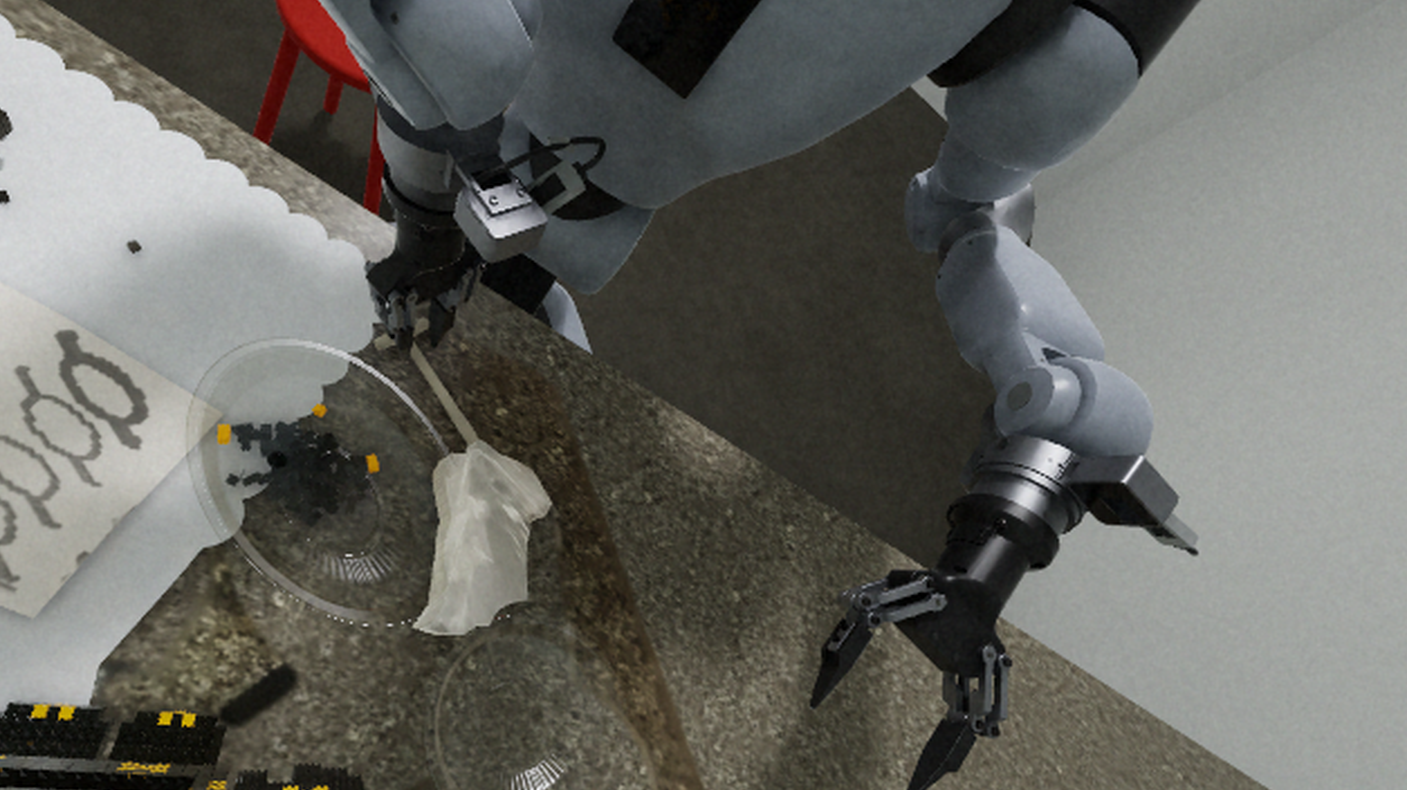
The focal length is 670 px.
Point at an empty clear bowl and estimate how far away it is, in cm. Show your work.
Position in the image: (523, 764)
Edges: (424, 732), (630, 732)
Apparent size = 630 - 424 = 206 px
True size ≈ 17.0 cm
Distance = focal length · true size / apparent size = 670 · 17.0 / 206 = 55.3 cm
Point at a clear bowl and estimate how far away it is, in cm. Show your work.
Position in the image: (373, 548)
Edges: (310, 619), (326, 345)
Apparent size = √((326 - 310)² + (619 - 345)²) = 274 px
True size ≈ 21.0 cm
Distance = focal length · true size / apparent size = 670 · 21.0 / 274 = 51.4 cm
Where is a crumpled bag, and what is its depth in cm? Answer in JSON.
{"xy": [512, 503], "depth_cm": 55.5}
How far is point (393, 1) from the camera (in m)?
0.320
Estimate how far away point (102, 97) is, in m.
0.562
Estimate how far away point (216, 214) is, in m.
0.577
